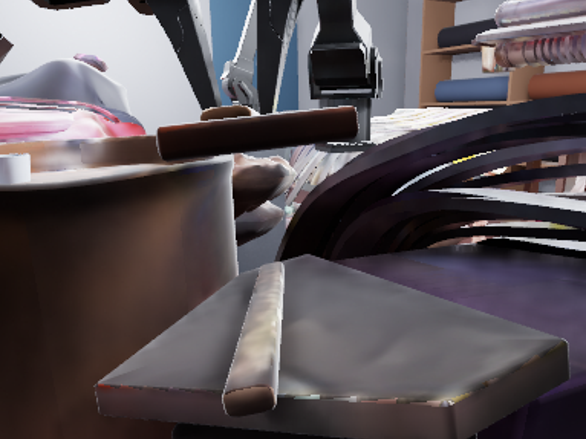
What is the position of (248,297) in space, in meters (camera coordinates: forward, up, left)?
(0.260, -0.040, 0.023)

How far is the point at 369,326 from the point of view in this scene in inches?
7.16

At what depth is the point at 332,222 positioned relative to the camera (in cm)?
45.0

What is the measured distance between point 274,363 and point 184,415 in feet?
0.123

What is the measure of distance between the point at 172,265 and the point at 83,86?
138.7 centimetres

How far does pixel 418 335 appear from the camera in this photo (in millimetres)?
164

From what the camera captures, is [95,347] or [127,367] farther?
[95,347]

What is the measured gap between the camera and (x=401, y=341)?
0.531ft

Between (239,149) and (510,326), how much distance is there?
100 millimetres

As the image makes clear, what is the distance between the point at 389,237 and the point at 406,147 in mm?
201

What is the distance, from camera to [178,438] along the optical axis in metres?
0.175

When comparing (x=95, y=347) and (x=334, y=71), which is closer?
(x=95, y=347)

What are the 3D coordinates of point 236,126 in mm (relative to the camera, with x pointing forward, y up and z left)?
(157, 28, 17)

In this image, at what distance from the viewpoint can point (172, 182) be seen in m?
0.253

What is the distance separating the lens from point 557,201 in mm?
298

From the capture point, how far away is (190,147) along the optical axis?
0.155 metres

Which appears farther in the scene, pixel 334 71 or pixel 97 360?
pixel 334 71
